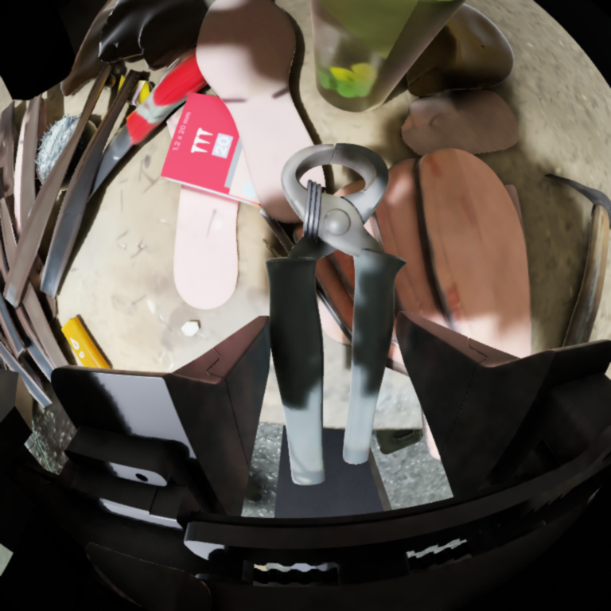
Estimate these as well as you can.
Distance, the spot at column 123, row 41 to the brown wooden handled hammer located at column 582, row 328? I need it in inches. Round it. Return JSON.
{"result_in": 19}
Find the depth of the spot at column 107, row 298. I need it in inches. Round it. Return JSON.
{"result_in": 8}
ok so the spot at column 40, row 395 and the red handled knife located at column 169, row 99, which one is further away from the camera in this shot
Return JSON.
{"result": "spot at column 40, row 395"}
How far would I have to move to get from the red handled knife located at column 169, row 99 to the spot at column 40, row 395 in a straight line? I need it in inches. Round it. Return JSON.
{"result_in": 12}
